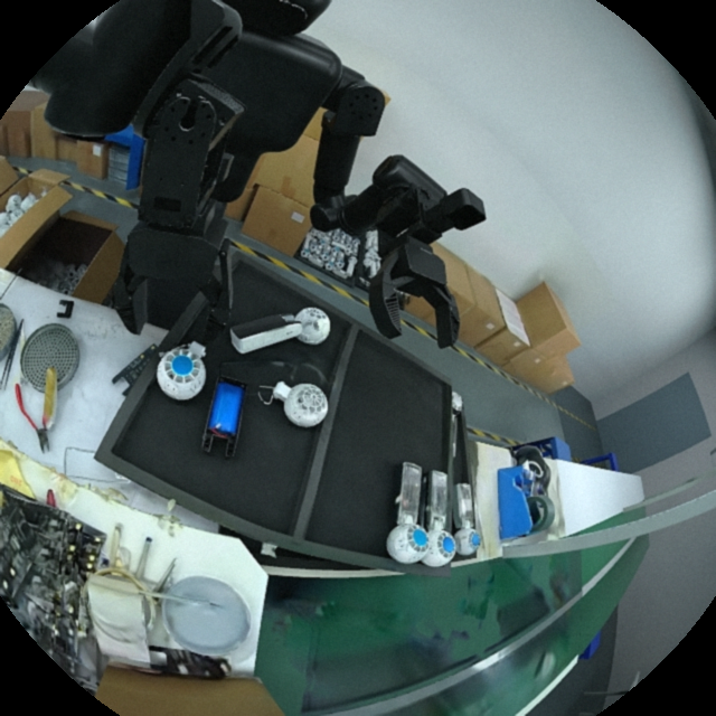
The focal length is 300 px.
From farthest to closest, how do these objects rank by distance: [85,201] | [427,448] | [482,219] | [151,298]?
[85,201], [151,298], [427,448], [482,219]

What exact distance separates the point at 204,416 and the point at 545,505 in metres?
0.774

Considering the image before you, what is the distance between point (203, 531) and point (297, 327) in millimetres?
328

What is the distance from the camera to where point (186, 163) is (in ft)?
0.434

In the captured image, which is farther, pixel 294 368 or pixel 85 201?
pixel 85 201

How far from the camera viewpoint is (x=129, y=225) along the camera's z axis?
1.210 meters

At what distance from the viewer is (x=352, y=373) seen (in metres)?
0.539

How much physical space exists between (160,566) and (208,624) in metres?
0.089

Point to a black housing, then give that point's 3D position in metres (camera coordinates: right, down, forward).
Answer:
(220, 423), at (-0.177, 0.084, 0.348)

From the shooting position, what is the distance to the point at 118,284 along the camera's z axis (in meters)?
0.210

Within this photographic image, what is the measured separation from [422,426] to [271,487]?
323mm

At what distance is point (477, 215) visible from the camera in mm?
336

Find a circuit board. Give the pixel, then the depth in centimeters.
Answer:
(73, 535), 16.8 centimeters

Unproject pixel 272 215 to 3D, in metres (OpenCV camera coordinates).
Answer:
(-0.494, -0.824, 1.528)

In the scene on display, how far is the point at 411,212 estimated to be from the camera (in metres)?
0.403

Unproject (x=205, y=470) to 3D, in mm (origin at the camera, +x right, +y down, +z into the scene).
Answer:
(-195, 144, 326)

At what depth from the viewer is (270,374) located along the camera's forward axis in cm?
44.7

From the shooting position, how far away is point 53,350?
295mm

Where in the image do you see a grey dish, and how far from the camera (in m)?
(205,620), 0.213 m

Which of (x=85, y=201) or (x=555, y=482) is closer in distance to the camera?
(x=555, y=482)
